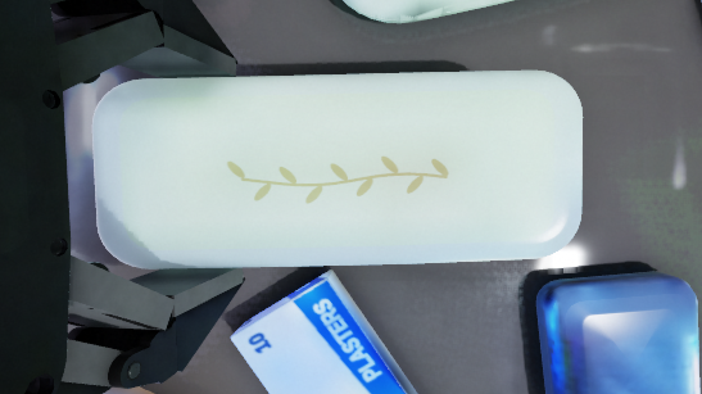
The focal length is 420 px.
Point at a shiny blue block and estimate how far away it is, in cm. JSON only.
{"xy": [605, 363], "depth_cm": 17.5}
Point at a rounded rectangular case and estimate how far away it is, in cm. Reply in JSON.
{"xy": [272, 136], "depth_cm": 13.5}
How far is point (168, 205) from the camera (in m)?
0.135
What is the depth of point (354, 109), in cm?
13.5
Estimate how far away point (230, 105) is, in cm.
13.4
